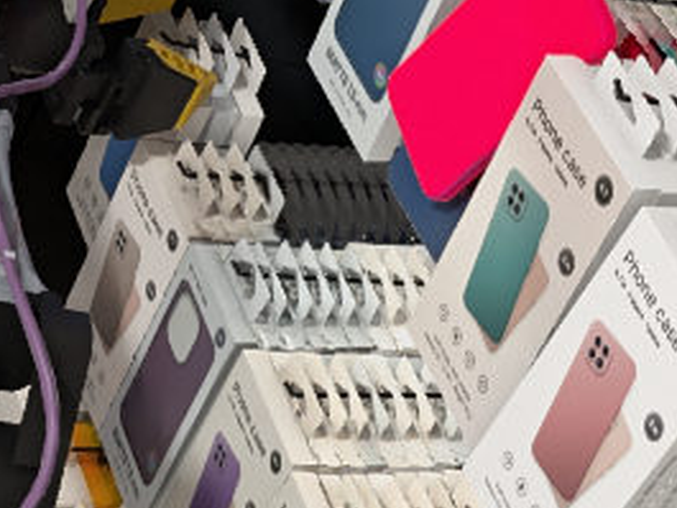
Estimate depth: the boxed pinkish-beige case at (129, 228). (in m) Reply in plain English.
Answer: Estimated at 1.43 m.
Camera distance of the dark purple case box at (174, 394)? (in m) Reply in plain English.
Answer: Roughly 1.38 m.
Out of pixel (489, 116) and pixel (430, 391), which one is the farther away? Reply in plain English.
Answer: I think pixel (430, 391).
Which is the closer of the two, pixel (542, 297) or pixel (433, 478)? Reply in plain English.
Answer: Pixel (542, 297) is nearer the lens.
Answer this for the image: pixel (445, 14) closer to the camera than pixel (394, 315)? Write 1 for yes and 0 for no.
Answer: 1
